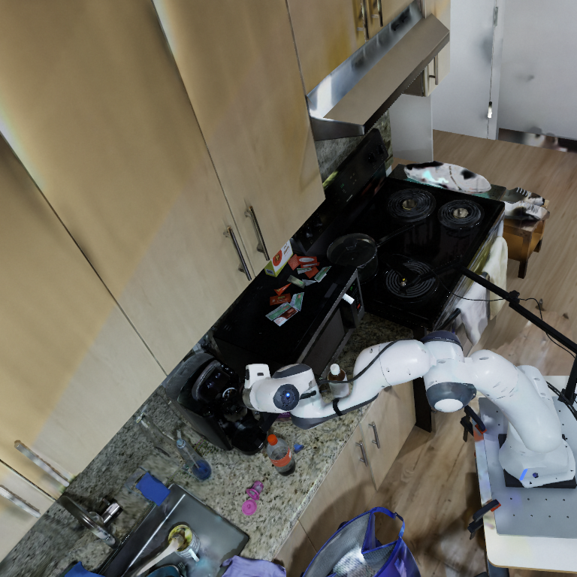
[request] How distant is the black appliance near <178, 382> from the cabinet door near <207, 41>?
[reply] roughly 1.06 meters
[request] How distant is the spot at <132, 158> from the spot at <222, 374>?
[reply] roughly 0.79 meters
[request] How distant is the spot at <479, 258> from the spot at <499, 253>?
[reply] roughly 0.08 meters
